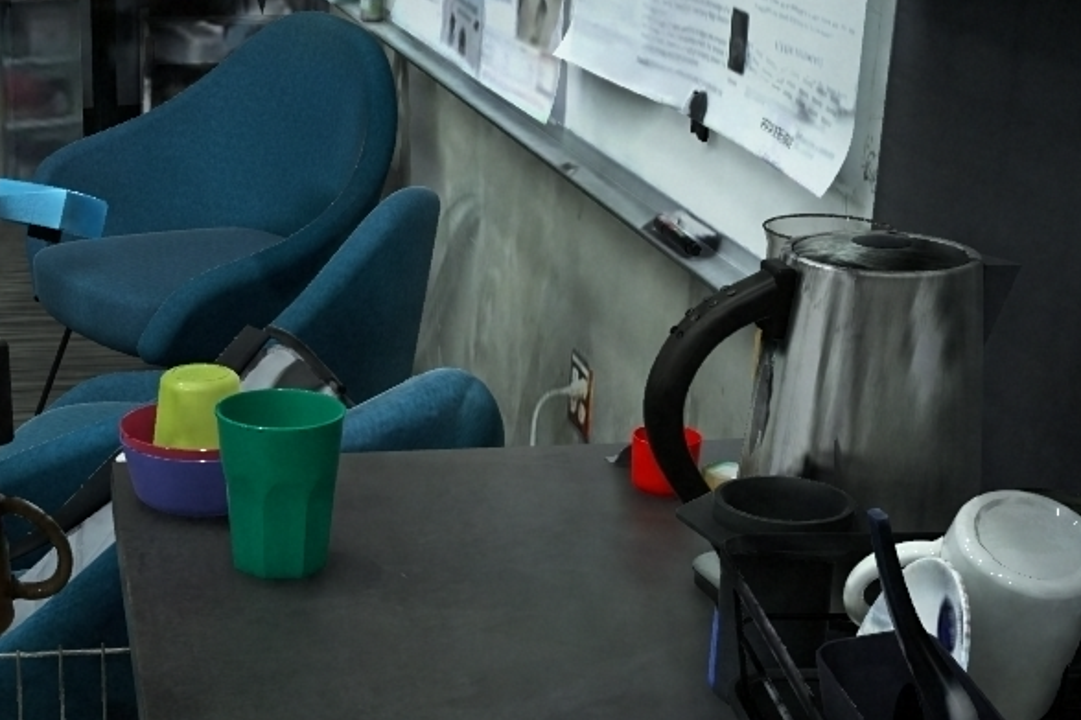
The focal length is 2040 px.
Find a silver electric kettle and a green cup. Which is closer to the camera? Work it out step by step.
Silver electric kettle: pixel (890, 411), depth: about 120.4 cm
Green cup: pixel (280, 538), depth: about 134.9 cm
Compare the depths: 120.4 < 134.9
Closer to the camera: silver electric kettle
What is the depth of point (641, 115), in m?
2.673
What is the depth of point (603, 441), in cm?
297.9
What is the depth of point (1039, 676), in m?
1.025
